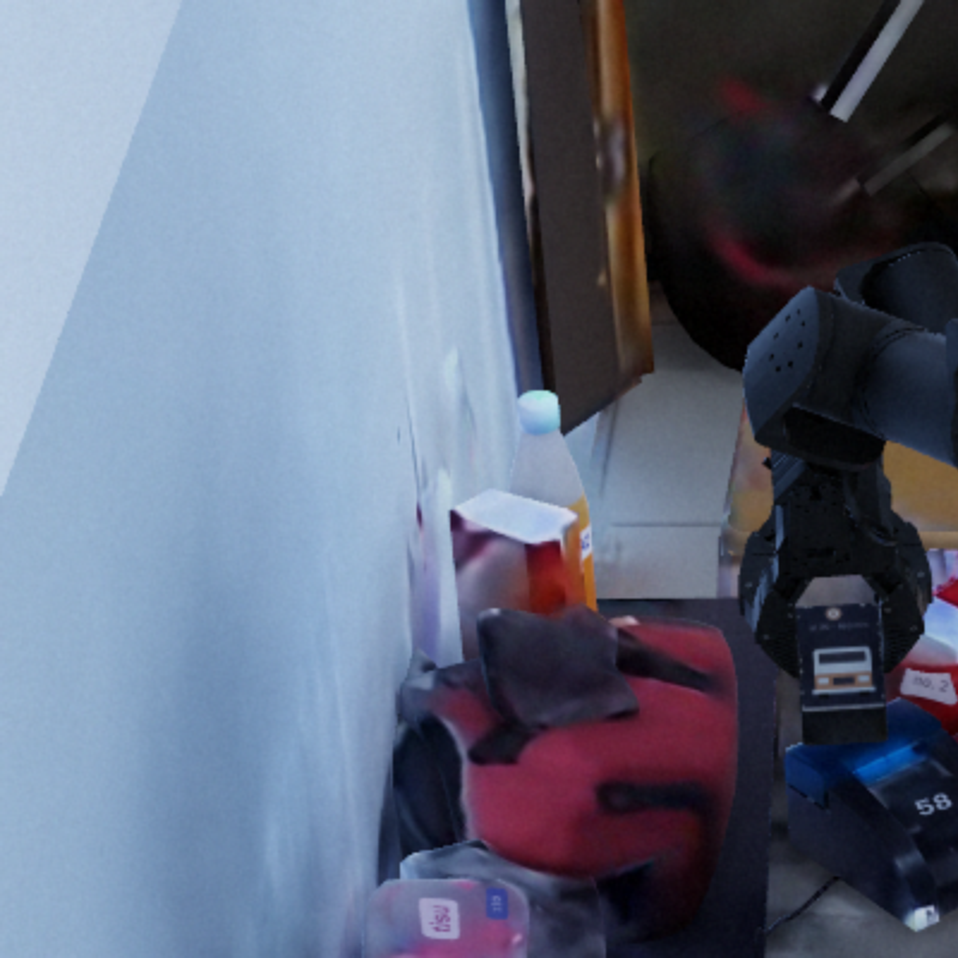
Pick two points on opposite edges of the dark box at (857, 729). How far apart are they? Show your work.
Real size ~ 6.0 cm
Opposite edges: (802, 733), (888, 728)
Apparent size = sqrt((888 - 802)**2 + (733 - 728)**2) = 86 px
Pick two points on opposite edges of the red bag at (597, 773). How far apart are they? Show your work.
Real size ~ 28.9 cm
Opposite edges: (393, 740), (732, 796)
Apparent size = sqrt((732 - 393)**2 + (796 - 740)**2) = 344 px
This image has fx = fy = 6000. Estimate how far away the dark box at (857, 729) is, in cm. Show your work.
Distance from the camera = focal length * real size / apparent size = 6000 * 6.0 / 86 = 418.6 cm
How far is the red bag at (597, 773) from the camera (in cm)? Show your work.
Distance from the camera = focal length * real size / apparent size = 6000 * 28.9 / 344 = 504.1 cm
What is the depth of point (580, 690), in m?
4.751
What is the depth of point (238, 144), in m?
4.168
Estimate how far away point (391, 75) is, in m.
4.857
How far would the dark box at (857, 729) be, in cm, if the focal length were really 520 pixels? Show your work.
Distance from the camera = focal length * real size / apparent size = 520 * 6.0 / 86 = 36.3 cm
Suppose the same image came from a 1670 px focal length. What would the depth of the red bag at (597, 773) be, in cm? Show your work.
Distance from the camera = focal length * real size / apparent size = 1670 * 28.9 / 344 = 140.3 cm
